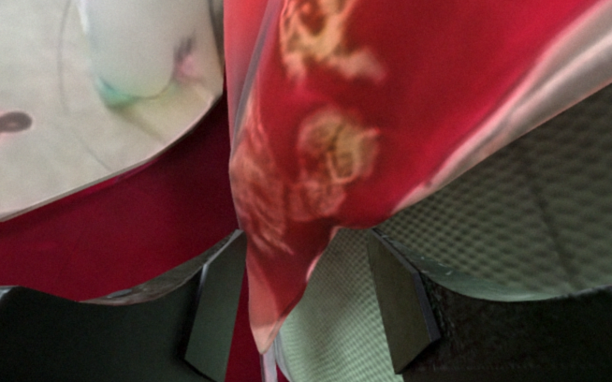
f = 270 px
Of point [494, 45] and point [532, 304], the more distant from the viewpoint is point [494, 45].
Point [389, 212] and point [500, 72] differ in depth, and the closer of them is point [500, 72].
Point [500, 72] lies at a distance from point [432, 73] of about 2 cm.
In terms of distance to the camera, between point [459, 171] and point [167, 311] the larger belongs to point [459, 171].
